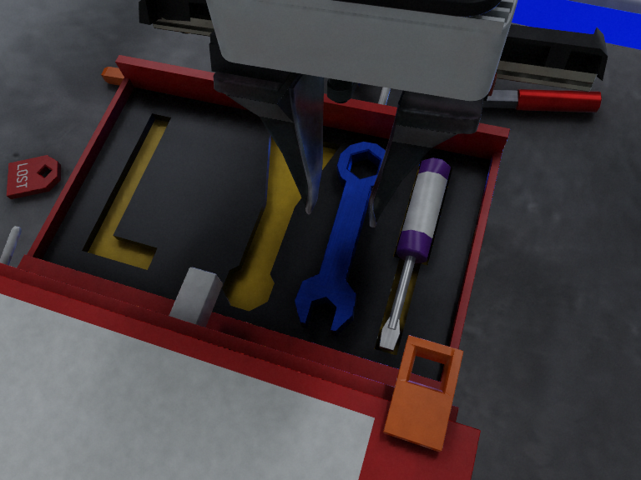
How far is the spanner seen at (x=319, y=287) from me, looking through this camera? I need it in cm. 27.3 cm.
Depth check: is the red tag seen at (x=21, y=172) in front of the screwdriver seen at (x=431, y=200) from the camera's point of view? Yes or no? No.
Which is nearest the camera out of the point at (x=289, y=115) and the point at (x=595, y=198)? The point at (x=289, y=115).
Estimate how far from the lens the point at (x=435, y=318) is. I need it in cm. 27.2 cm.
Looking from the camera, how much further away is the point at (x=196, y=43) than the point at (x=8, y=437)? I need it in cm. 25.1 cm.
